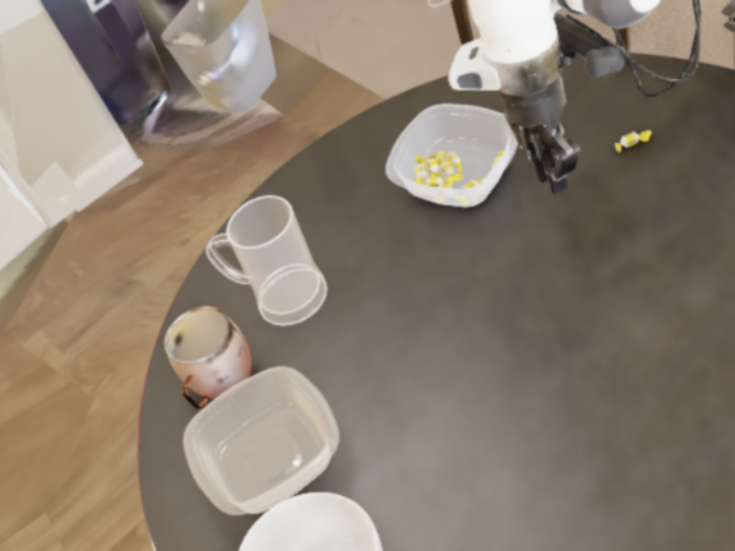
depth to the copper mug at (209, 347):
1.39 meters
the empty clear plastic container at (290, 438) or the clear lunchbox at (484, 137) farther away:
the clear lunchbox
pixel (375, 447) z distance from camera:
1.25 meters
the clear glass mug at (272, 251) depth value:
1.30 meters
